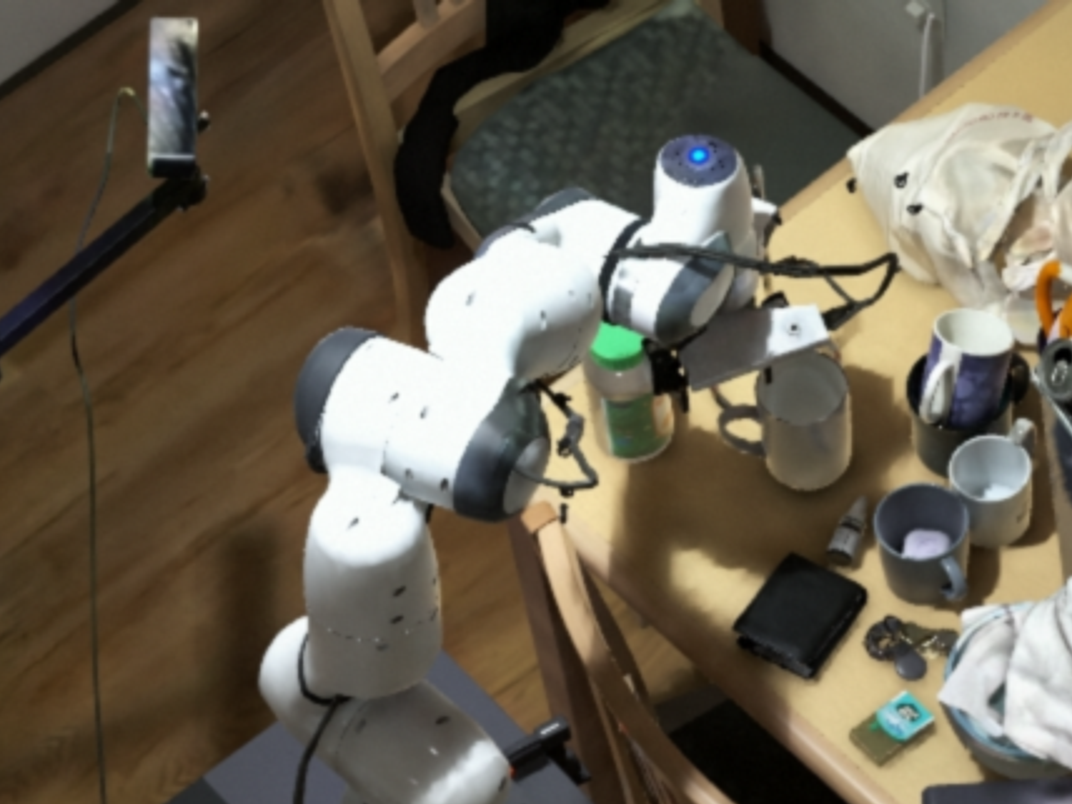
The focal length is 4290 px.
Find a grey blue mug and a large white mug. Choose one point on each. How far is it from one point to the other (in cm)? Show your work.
Grey blue mug: at (938, 514), depth ≈ 405.9 cm
Large white mug: at (787, 427), depth ≈ 405.0 cm
Difference across the image ≈ 16.5 cm
Depth difference = 405.9 - 405.0 = 0.9 cm
Straight-line distance = √(difference across the image² + depth difference²) = √(16.5² + 0.9²) = 16.5 cm
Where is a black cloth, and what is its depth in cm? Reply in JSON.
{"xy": [527, 26], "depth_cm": 487.0}
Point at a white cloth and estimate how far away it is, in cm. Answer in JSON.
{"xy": [1060, 672], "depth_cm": 385.1}
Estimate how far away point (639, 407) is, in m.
4.112
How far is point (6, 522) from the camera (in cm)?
520.1
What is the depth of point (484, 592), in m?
5.060
